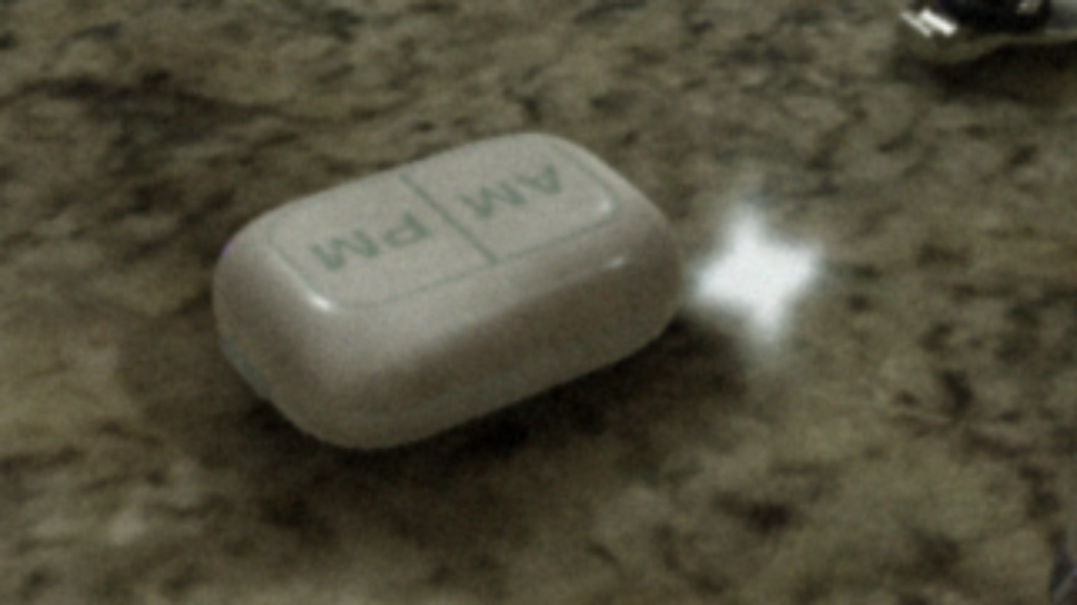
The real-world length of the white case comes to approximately 6 centimetres.
